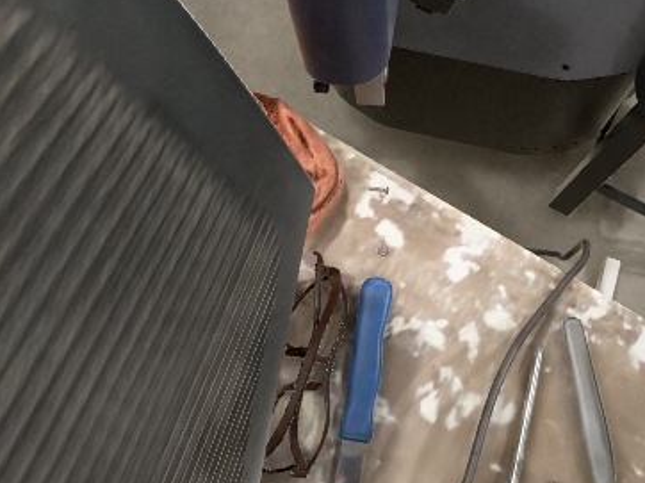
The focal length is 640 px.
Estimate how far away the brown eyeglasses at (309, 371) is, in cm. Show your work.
Physical span ≈ 13.7 cm
Edges: (290, 473), (329, 267)
Span in pixels = √((329 − 290)² + (473 − 267)²) = 210 px
Depth = focal length × physical span ÷ span in pixels = 640 × 13.7 ÷ 210 = 41.8 cm
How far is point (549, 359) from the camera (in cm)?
43.9
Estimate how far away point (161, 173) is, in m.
0.195
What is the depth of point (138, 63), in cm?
18.1
